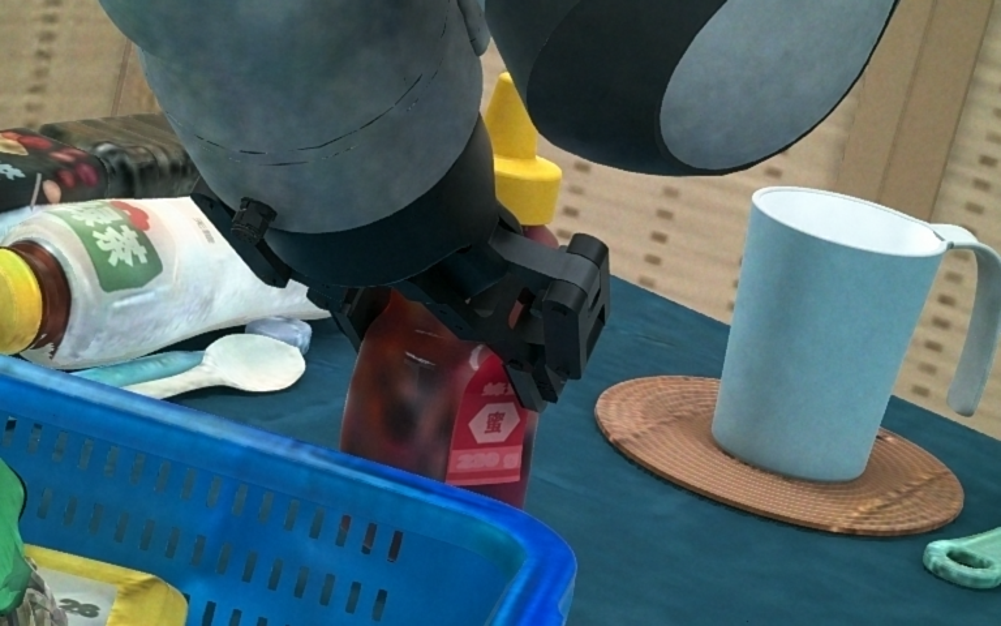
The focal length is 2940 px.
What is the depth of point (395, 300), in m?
0.977
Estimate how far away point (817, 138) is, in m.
1.743
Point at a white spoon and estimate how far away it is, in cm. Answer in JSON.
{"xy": [282, 368], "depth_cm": 117.2}
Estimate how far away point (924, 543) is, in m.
1.158
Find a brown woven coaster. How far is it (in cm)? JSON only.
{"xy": [651, 420], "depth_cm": 121.1}
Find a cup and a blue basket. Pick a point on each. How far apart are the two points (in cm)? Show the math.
Cup: at (780, 412), depth: about 117.2 cm
Blue basket: at (505, 558), depth: about 79.1 cm
Gap in the image plane: about 11.3 cm
Depth gap = 117.2 - 79.1 = 38.1 cm
Total distance = sqrt(gap in the image plane^2 + depth gap^2) = sqrt(11.3^2 + 38.1^2) = 39.7 cm
